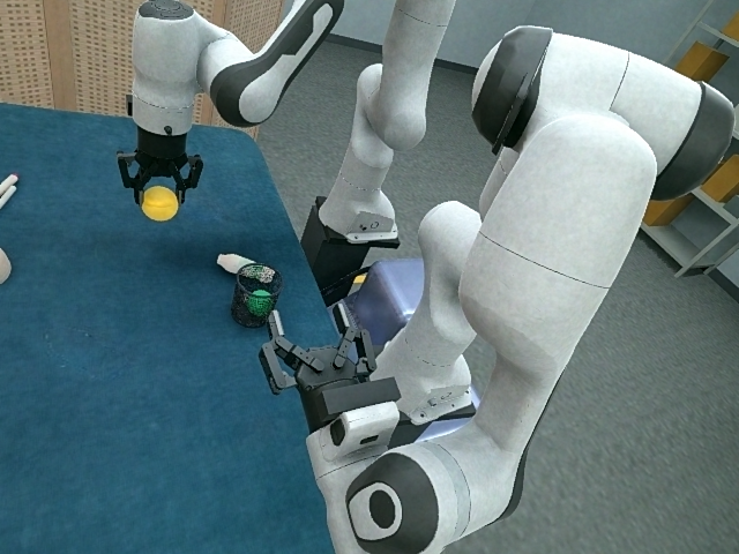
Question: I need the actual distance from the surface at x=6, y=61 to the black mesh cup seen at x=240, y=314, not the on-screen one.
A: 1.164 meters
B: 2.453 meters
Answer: A

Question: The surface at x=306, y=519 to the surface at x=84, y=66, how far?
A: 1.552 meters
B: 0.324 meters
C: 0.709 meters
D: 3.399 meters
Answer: A

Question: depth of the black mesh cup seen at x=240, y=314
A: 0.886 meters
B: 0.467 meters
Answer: A

